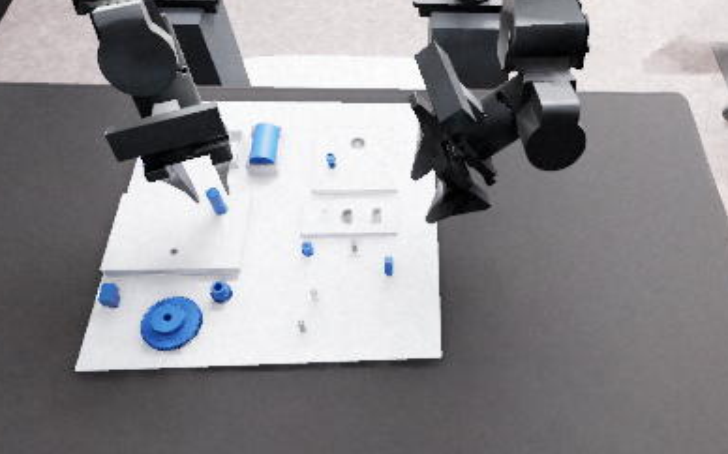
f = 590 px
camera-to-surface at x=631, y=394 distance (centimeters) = 61.6
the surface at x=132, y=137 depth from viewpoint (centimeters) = 55.0
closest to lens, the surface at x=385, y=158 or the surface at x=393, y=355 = surface at x=393, y=355
